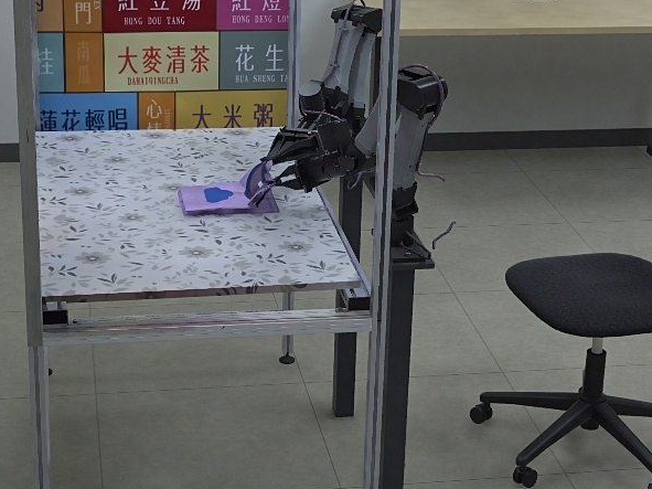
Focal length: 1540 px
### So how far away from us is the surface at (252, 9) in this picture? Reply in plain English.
About 4.2 m.

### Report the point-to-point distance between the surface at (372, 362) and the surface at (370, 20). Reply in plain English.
Around 1.0 m.

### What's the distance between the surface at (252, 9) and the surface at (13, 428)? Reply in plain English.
About 1.3 m.

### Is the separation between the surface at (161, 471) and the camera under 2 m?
no

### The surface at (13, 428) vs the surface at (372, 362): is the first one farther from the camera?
yes

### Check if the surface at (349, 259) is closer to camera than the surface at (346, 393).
yes

